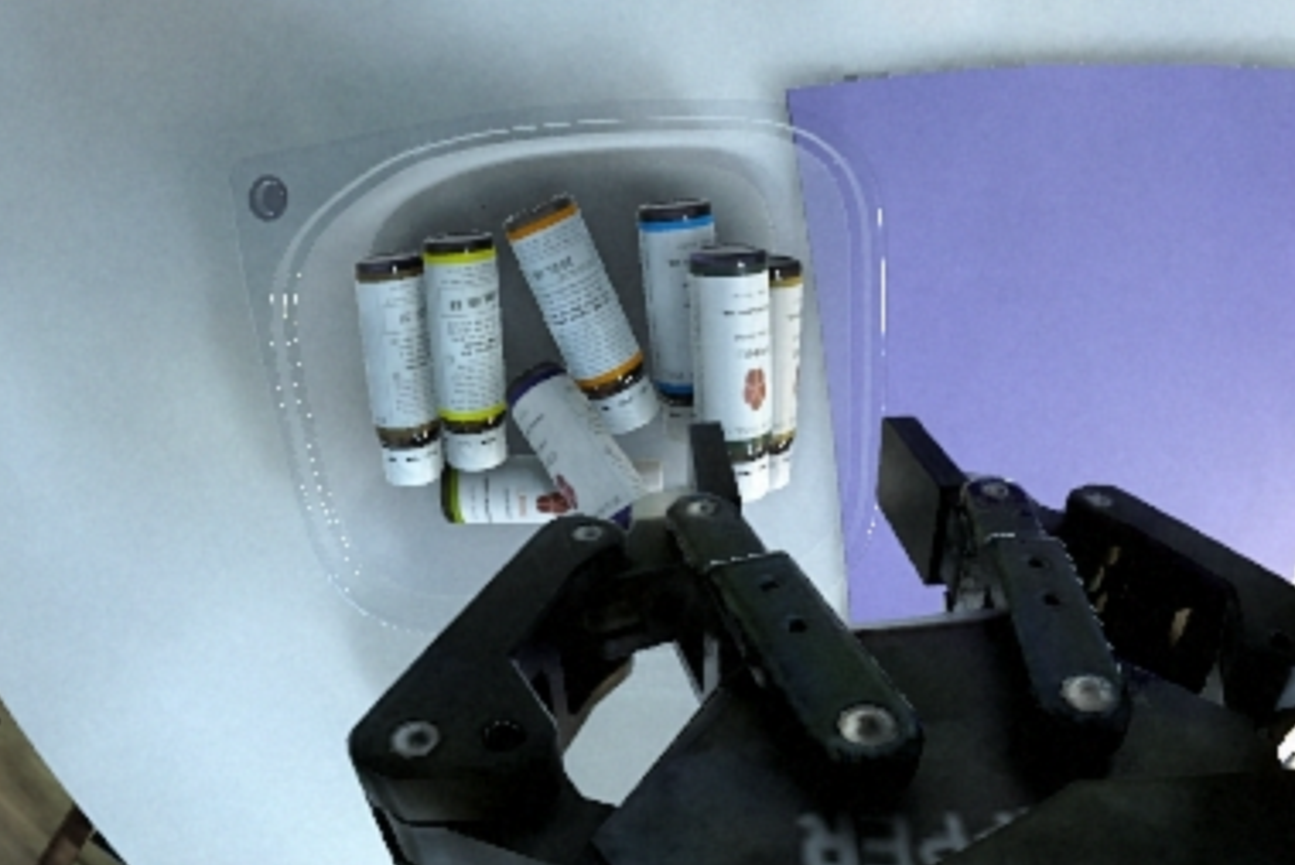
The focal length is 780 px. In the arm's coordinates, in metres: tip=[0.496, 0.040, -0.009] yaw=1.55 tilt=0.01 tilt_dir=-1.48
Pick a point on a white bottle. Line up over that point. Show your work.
White bottle: pixel (394, 415)
Spot straight below the gripper: (762, 369)
Error right in the picture ≈ -0.119 m
Error up in the picture ≈ -0.015 m
Picture right, in the arm's axes = (cos(yaw), sin(yaw)) = (cos(1.55), sin(1.55)) = (0.021, 1.000)
Picture up, in the arm's axes = (-sin(yaw), cos(yaw)) = (-1.000, 0.021)
Move = error right * picture right + error up * picture up = -0.119 * (0.021, 1.000) + (-0.015) * (-1.000, 0.021) = (0.013, -0.119) m
Goal = tip + move = (0.496, 0.040) + (0.013, -0.119) = (0.509, -0.079) m
Distance to move = sqrt(0.013^2 + (-0.119)^2) = 0.120 m
Already lined up (within 0.02 m)? 0.120 >= 0.02, so no
